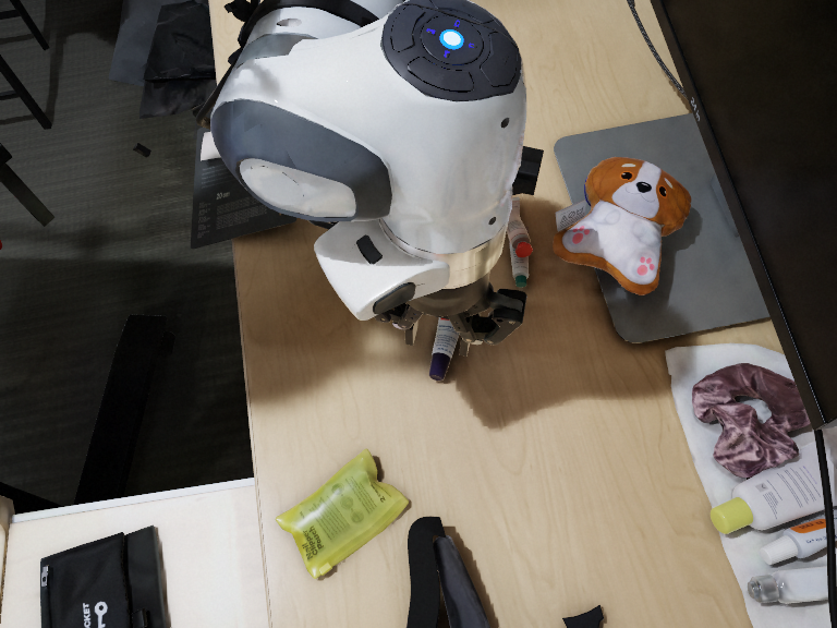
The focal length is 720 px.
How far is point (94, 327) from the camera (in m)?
1.57
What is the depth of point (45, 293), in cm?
161.2
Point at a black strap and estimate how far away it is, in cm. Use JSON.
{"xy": [464, 603], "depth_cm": 55.7}
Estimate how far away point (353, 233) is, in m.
0.48
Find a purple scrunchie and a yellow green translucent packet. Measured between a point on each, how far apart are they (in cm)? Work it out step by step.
Purple scrunchie: at (742, 446), depth ≈ 61.3 cm
Yellow green translucent packet: at (363, 508), depth ≈ 60.8 cm
Offset across the image ≈ 32.5 cm
Depth offset = 61.3 - 60.8 = 0.5 cm
Distance = √(offset across the image² + depth offset²) = √(32.5² + 0.5²) = 32.5 cm
